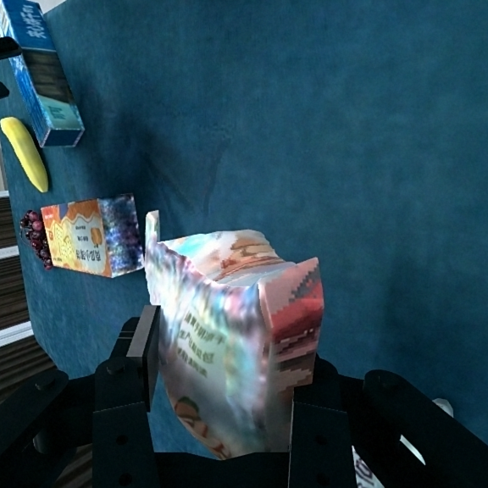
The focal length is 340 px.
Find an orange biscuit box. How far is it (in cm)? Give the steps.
Position in the image: (80, 231)
Endpoints: (86, 199), (99, 275)
Apparent size = sqrt((99 - 86)**2 + (275 - 199)**2) = 77 px
Physical size ~ 9.7 cm
Distance from the camera = focal length * physical size / apparent size = 340 * 9.7 / 77 = 42.8 cm
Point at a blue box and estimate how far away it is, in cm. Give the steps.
Position in the image: (63, 122)
Endpoints: (17, 80), (60, 65)
Apparent size = sqrt((60 - 17)**2 + (80 - 65)**2) = 46 px
Physical size ~ 6.5 cm
Distance from the camera = focal length * physical size / apparent size = 340 * 6.5 / 46 = 48.0 cm
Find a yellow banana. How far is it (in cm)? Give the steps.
Position in the image: (33, 162)
Endpoints: (8, 117), (47, 188)
Apparent size = sqrt((47 - 8)**2 + (188 - 117)**2) = 81 px
Physical size ~ 15.7 cm
Distance from the camera = focal length * physical size / apparent size = 340 * 15.7 / 81 = 65.9 cm
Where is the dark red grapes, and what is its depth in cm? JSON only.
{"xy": [38, 227], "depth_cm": 65.3}
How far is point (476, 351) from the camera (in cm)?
20.3
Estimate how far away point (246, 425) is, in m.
0.100
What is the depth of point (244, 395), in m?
0.096
